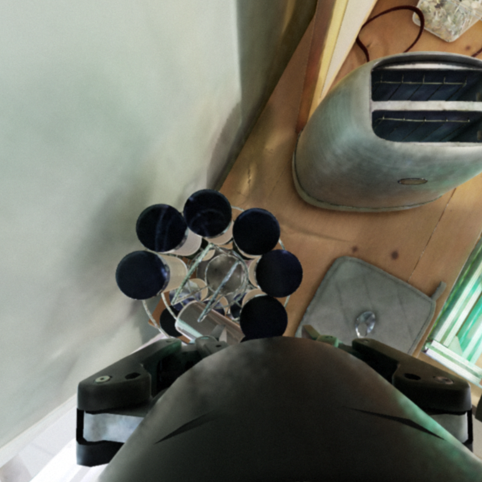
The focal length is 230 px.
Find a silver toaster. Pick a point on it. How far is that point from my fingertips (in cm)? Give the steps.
Where the fingertips would meet: pixel (263, 338), depth ≈ 18.7 cm
Silver toaster: pixel (422, 136), depth ≈ 33.6 cm
Ahead = object depth − fingertip depth = 33.6 − 18.7 = 14.9 cm
Right of the fingertips ≈ 23.6 cm
Down from the fingertips ≈ -24.0 cm
Distance = √(ahead² + right² + down²) = √(14.9² + 23.6² + (-24.0)²) = 36.8 cm
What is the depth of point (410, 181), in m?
0.31
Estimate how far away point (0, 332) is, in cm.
18.6
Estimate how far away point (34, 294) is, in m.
0.20
